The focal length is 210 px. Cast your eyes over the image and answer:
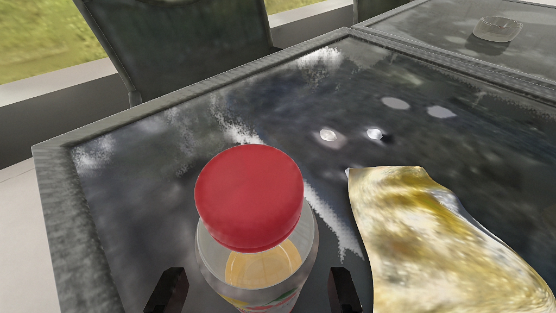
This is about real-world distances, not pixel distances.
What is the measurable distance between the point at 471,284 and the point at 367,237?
0.300 ft

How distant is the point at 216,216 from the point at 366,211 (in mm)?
227

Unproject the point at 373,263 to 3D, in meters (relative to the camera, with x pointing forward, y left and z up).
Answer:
(0.214, -0.097, -0.108)

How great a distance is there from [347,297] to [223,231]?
0.204 ft

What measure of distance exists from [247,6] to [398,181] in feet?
2.25

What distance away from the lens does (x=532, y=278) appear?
193mm

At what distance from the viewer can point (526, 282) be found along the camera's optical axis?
19.0 centimetres

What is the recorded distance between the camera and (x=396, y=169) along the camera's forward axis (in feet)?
0.93

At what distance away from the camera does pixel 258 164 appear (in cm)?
7.7

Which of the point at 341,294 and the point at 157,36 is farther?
the point at 157,36

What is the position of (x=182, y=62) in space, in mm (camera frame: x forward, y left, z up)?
(619, 278, 274)

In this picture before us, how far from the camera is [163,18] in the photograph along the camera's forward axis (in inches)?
22.42

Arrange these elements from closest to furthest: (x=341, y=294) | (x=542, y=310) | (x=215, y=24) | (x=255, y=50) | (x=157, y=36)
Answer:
1. (x=341, y=294)
2. (x=542, y=310)
3. (x=157, y=36)
4. (x=215, y=24)
5. (x=255, y=50)

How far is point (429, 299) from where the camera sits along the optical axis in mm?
190

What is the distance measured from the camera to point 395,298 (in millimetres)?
195

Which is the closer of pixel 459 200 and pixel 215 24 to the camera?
pixel 459 200

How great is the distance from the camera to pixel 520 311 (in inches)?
7.04
